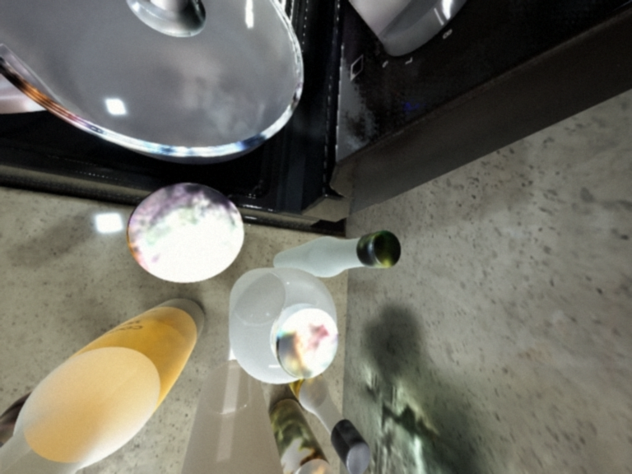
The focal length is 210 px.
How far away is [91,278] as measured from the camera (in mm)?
244

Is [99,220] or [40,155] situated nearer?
[40,155]

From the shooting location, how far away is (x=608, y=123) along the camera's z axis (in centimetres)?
12.5

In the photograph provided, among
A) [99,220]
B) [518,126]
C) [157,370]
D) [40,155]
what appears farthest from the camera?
[99,220]

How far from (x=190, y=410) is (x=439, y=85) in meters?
0.400

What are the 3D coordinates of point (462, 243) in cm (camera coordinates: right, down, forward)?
(13.9, 0.6, 19.5)

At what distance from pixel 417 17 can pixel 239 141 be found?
0.161 metres

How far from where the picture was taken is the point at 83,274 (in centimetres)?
24.1

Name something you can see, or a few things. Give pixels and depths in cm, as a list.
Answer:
- translucent container (293,342): 11.6 cm
- bottle (102,386): 9.9 cm

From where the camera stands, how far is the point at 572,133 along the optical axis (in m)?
0.138

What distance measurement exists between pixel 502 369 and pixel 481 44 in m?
0.207

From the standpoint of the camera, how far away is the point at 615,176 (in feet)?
0.393

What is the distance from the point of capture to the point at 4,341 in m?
0.212

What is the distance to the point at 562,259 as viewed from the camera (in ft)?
0.441

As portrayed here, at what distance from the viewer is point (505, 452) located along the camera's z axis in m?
0.147

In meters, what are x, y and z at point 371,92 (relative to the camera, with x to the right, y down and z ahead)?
(0.036, -0.093, 0.132)

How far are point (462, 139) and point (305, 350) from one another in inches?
5.76

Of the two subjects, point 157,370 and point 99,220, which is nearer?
point 157,370
